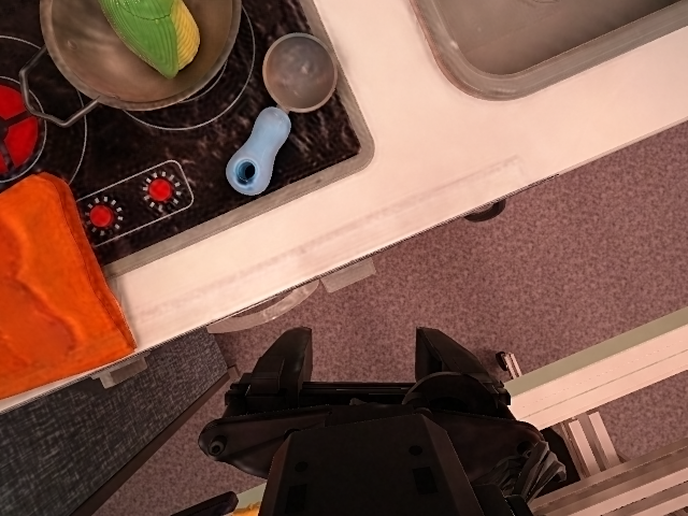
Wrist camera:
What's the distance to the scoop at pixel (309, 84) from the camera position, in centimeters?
20.1 cm.

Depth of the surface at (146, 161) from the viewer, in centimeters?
20.6 cm.

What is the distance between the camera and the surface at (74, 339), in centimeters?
20.5 cm.

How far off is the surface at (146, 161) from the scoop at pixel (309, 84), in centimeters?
10.1 cm.

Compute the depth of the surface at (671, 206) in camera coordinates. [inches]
32.6 in.

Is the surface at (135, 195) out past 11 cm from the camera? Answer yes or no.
Yes.

